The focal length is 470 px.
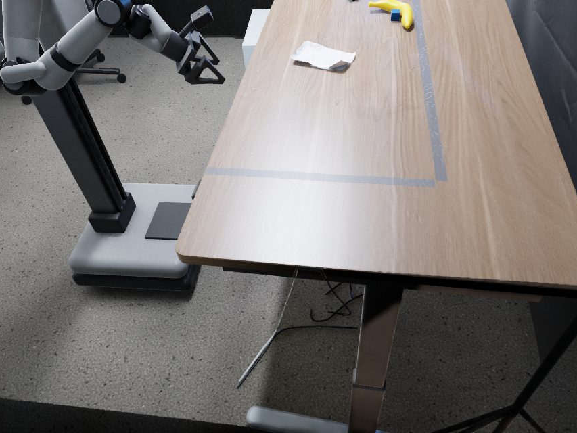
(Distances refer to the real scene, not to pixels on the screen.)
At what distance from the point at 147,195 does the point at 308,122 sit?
114.8cm

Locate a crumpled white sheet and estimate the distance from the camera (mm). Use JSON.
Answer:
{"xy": [340, 59], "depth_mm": 1258}

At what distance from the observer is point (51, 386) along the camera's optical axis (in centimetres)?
165.3

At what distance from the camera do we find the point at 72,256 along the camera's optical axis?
5.941 ft

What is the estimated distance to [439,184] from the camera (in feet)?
3.008

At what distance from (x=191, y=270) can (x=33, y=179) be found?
1.181m

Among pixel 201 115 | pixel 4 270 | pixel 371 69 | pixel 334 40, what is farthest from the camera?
pixel 201 115

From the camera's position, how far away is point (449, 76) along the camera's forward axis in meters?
1.175

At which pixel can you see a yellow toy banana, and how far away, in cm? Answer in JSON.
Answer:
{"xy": [388, 6], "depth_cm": 141.8}

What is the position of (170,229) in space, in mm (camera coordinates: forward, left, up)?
(1865, 473, -50)

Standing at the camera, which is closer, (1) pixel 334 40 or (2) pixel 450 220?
(2) pixel 450 220

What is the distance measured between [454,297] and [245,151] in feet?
3.803

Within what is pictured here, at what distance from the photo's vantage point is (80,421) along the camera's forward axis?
5.133 feet

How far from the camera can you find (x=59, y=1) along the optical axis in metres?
1.217

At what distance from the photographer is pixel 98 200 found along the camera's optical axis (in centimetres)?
178.1

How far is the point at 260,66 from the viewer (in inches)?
49.79

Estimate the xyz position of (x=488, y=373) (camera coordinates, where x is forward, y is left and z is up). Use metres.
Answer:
(1.588, -0.682, -0.533)

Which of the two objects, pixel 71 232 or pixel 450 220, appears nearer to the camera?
pixel 450 220

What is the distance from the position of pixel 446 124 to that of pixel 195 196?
0.576 metres
